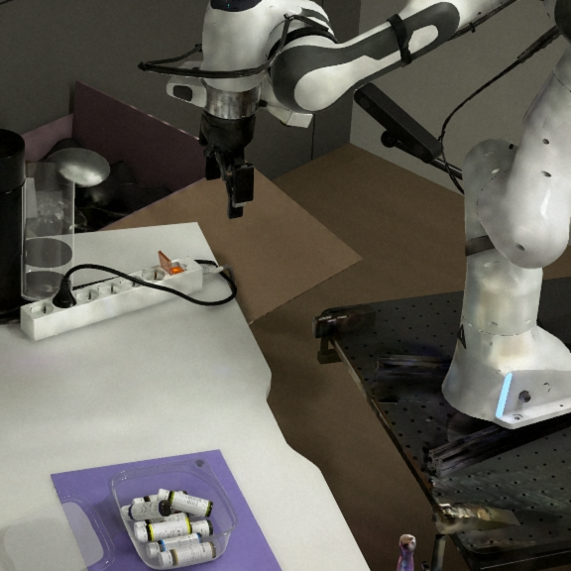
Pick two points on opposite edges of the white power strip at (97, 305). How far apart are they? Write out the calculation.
Physical span ~ 5.9 cm
Edge pixels: (91, 285), (102, 320)
Apparent span = sqrt((102 - 91)**2 + (320 - 285)**2) = 37 px
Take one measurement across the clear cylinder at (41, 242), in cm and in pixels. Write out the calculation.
Physical span ~ 8.5 cm
Edge pixels: (21, 242), (74, 242)
Apparent span = 74 - 21 = 53 px
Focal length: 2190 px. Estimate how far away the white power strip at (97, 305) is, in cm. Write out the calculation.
Depth = focal length * physical span / apparent span = 2190 * 5.9 / 37 = 349.2 cm
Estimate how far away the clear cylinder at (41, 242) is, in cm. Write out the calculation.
Depth = focal length * physical span / apparent span = 2190 * 8.5 / 53 = 351.2 cm
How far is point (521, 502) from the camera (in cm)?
314.0
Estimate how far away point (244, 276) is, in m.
4.253
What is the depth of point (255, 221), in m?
4.381
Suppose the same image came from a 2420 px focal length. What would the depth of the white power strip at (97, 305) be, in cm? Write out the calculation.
Depth = focal length * physical span / apparent span = 2420 * 5.9 / 37 = 385.9 cm
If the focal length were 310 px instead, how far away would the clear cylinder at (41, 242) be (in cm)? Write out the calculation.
Depth = focal length * physical span / apparent span = 310 * 8.5 / 53 = 49.7 cm
